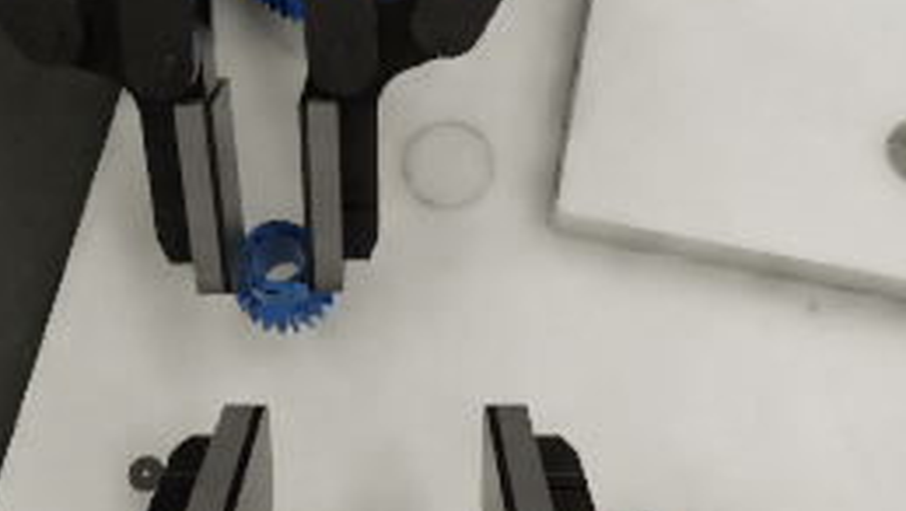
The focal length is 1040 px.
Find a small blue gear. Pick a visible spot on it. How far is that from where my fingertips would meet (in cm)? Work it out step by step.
Where the fingertips would meet: at (375, 472), depth ~ 16.8 cm
Small blue gear: at (281, 250), depth ~ 22.1 cm
Ahead = object depth - fingertip depth = 22.1 - 16.8 = 5.3 cm
Right of the fingertips ~ -2.1 cm
Down from the fingertips ~ -3.7 cm
Total distance = sqrt(ahead**2 + right**2 + down**2) = sqrt(5.3**2 + (-2.1)**2 + (-3.7)**2) = 6.8 cm
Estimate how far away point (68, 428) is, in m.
0.24
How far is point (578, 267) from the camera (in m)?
0.25
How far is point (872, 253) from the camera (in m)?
0.24
